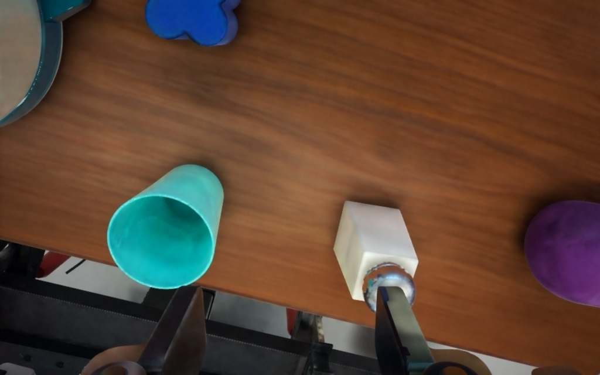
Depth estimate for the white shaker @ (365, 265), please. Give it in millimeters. 209 mm.
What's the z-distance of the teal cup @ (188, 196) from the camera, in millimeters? 194 mm.
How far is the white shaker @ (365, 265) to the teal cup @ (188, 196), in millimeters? 92 mm.
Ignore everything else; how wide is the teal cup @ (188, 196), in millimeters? 65 mm.
